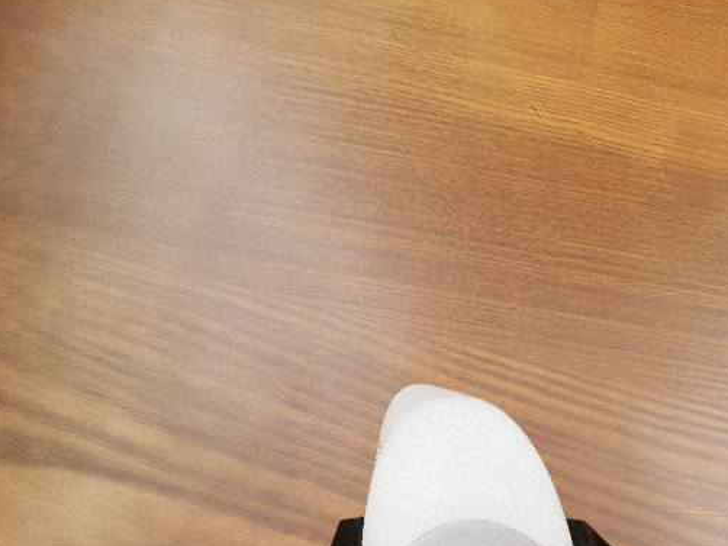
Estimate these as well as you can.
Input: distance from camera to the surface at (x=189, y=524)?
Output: 20.7cm.
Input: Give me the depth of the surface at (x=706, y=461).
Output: 21.3cm.
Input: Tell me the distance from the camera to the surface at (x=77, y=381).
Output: 21.6cm.
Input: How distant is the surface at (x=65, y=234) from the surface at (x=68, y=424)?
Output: 8.9cm.
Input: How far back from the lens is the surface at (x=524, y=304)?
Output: 22.3cm.
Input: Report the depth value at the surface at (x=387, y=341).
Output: 22.0cm.
